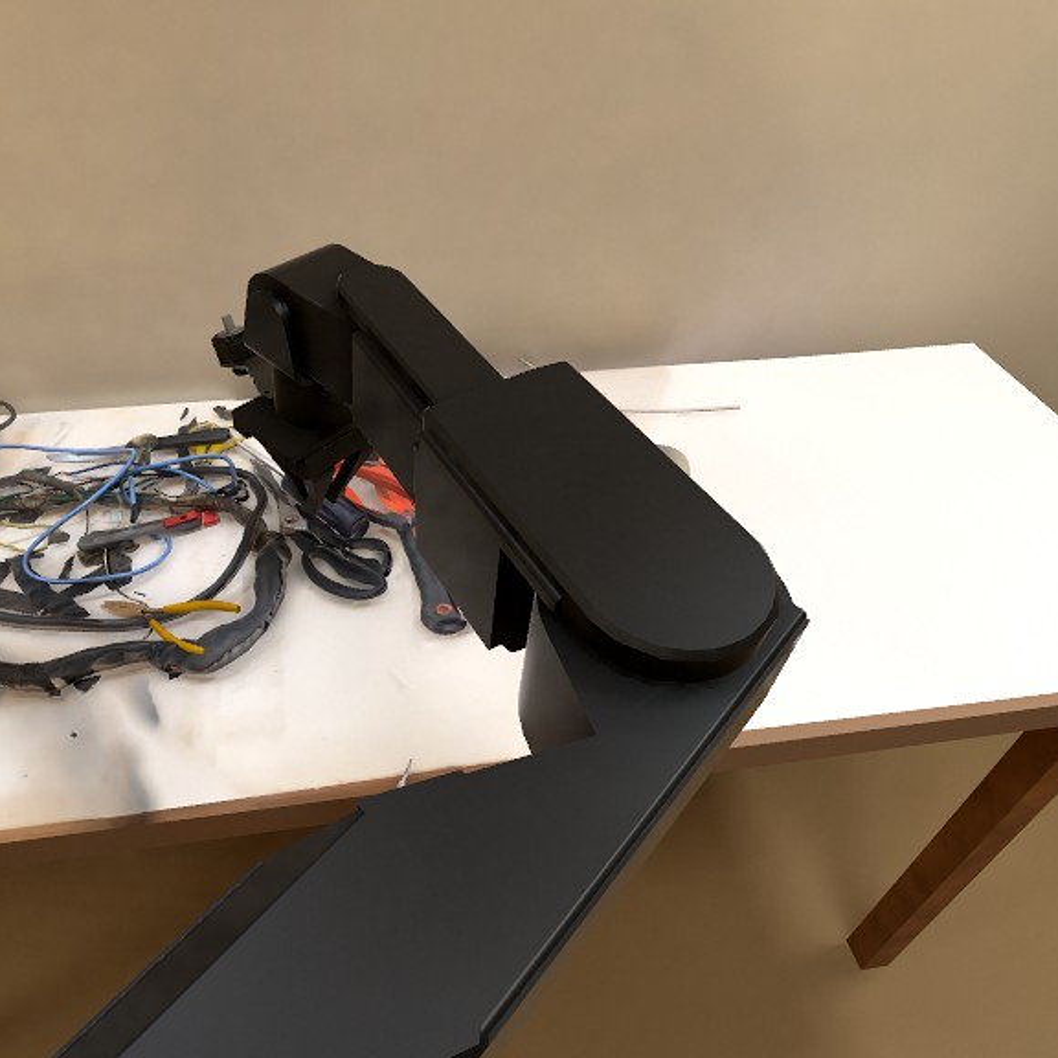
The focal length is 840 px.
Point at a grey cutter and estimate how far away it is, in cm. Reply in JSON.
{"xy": [96, 542], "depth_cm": 78.3}
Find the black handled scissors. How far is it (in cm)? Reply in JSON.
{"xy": [294, 518], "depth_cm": 81.5}
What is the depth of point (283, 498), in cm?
83.9
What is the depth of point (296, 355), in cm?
51.6
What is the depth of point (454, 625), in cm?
71.3
